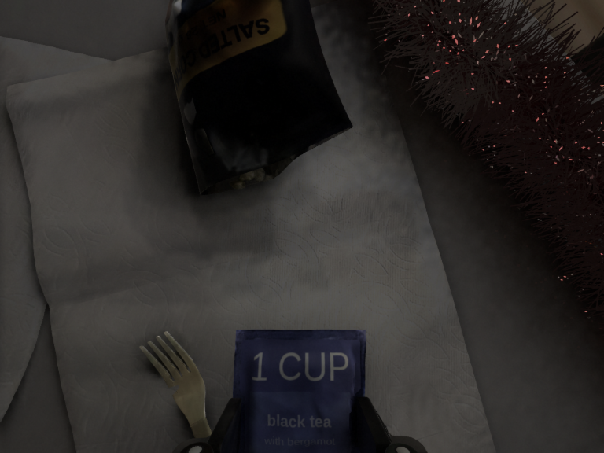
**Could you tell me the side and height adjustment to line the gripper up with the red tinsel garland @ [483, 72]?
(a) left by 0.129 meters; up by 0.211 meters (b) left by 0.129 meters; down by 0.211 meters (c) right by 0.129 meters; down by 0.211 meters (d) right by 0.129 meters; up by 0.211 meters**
d

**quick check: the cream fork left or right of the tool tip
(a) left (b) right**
a

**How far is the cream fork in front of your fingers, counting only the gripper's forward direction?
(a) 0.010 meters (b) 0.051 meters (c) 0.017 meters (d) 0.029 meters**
b

